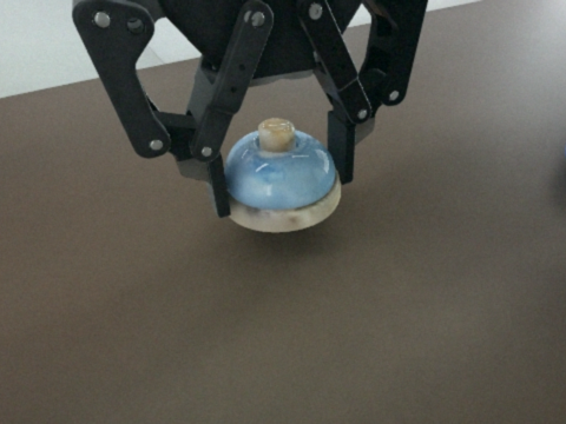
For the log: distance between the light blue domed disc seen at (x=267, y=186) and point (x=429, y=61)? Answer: 337 millimeters.
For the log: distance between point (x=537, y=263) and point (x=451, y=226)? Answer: 49 millimeters.
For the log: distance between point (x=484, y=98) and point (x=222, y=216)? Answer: 290 millimeters.
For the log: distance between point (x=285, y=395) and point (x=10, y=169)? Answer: 255 millimeters.
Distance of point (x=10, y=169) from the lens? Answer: 294 millimeters.
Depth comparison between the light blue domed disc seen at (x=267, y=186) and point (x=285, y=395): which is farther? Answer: The light blue domed disc seen at (x=267, y=186).
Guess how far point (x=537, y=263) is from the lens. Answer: 202 millimeters.
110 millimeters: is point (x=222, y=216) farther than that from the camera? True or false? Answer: True.
